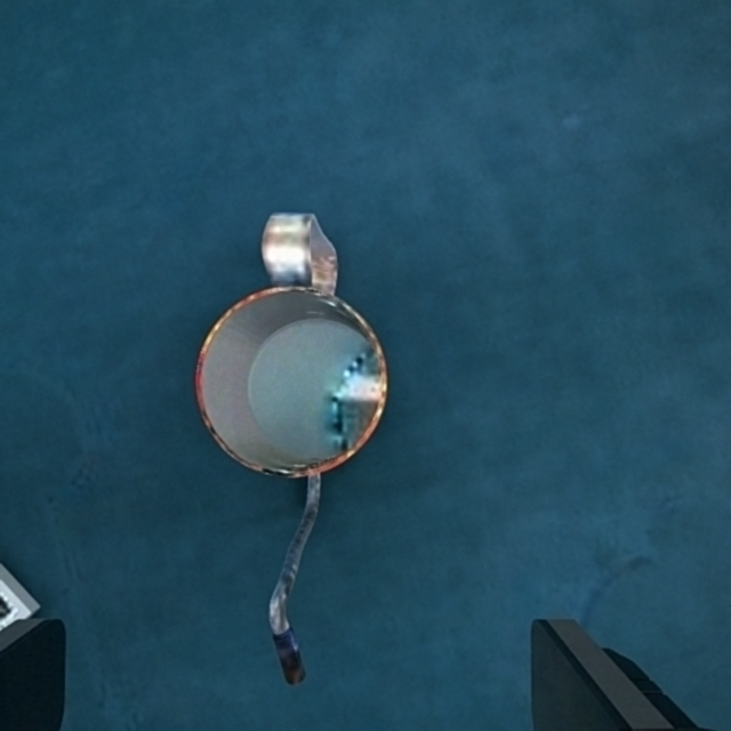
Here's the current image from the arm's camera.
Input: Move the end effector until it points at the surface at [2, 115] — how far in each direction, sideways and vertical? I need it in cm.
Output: You point straight at the surface at [2, 115] after moving 16.3 cm left and 18.4 cm up.
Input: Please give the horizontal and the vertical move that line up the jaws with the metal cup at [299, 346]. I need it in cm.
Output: Relative to where the gripper currently aims, the metal cup lies 1.9 cm left and 7.2 cm up.
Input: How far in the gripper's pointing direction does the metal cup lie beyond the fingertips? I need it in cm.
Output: The remaining forward travel before the fingers are even with the metal cup is 16.0 cm.
